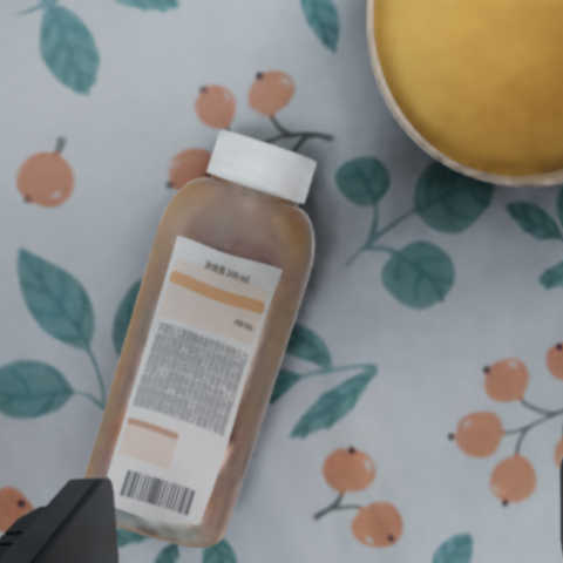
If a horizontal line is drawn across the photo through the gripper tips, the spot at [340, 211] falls above it.
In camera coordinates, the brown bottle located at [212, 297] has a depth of 11.2 inches.
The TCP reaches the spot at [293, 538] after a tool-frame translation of 0.6 inches left, 3.7 inches down and 7.2 inches forward.
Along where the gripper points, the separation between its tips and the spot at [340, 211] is 7.1 inches.
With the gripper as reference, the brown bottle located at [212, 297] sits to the left.
